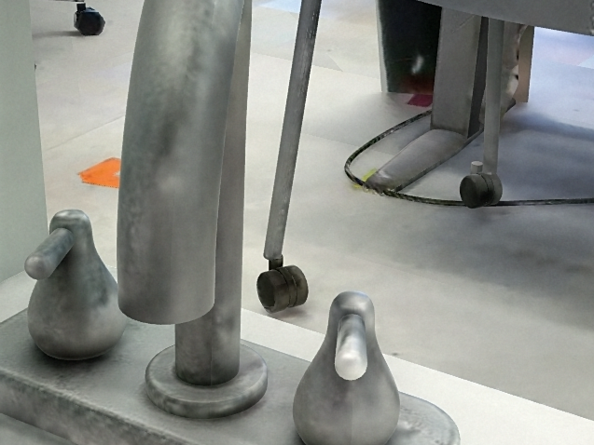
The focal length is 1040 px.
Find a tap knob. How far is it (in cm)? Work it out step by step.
Location: (62, 306)
Edges: (49, 224), (87, 358)
Size in pixels = √((87 − 49)² + (358 − 224)²) = 139 px
Real size ≈ 4.3 cm
Depth = focal length × real size / size in pixels = 1040 × 4.3 / 139 = 32.2 cm
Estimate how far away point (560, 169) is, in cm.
180.8
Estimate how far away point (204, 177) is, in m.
0.194
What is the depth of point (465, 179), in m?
1.590
